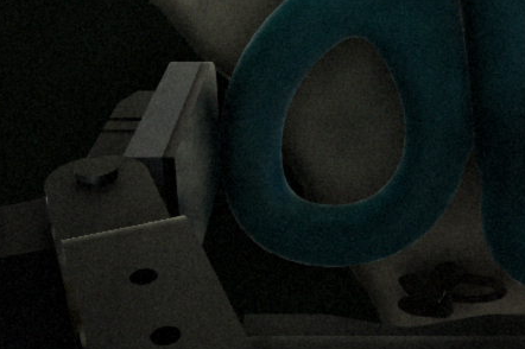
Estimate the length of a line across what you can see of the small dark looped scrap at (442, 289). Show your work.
Actual size ≈ 1.9 cm
Edges: (398, 305), (485, 275)
Size in the image = √((485 - 398)² + (305 - 275)²) = 92 px
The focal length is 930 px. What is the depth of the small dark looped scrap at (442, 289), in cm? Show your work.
Depth = focal length × actual size / size in the image = 930 × 1.9 / 92 = 19.2 cm
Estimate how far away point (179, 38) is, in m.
0.171
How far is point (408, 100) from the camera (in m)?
0.149
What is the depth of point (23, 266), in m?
0.105
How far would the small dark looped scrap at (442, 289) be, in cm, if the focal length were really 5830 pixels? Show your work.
Depth = focal length × actual size / size in the image = 5830 × 1.9 / 92 = 120.4 cm
